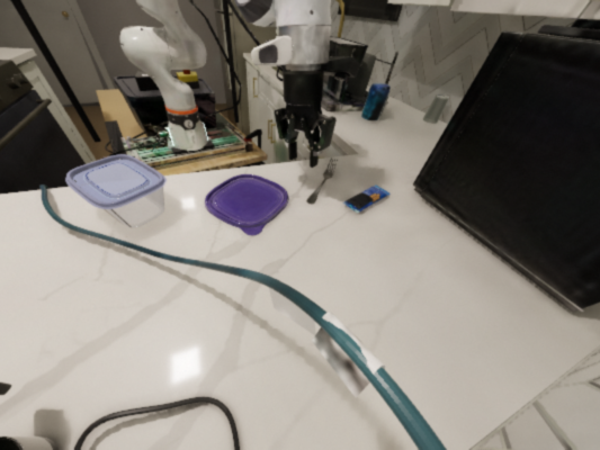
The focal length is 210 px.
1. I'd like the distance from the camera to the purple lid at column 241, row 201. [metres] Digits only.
0.481
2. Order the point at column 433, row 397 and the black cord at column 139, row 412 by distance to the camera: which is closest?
black cord at column 139, row 412
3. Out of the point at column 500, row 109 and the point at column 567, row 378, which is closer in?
point at column 567, row 378
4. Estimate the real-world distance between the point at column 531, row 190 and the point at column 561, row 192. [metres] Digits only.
0.033
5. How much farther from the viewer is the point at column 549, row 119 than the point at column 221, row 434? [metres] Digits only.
0.116
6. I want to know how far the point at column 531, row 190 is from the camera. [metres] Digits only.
0.376
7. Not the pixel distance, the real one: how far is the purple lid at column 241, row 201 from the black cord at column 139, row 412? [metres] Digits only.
0.365
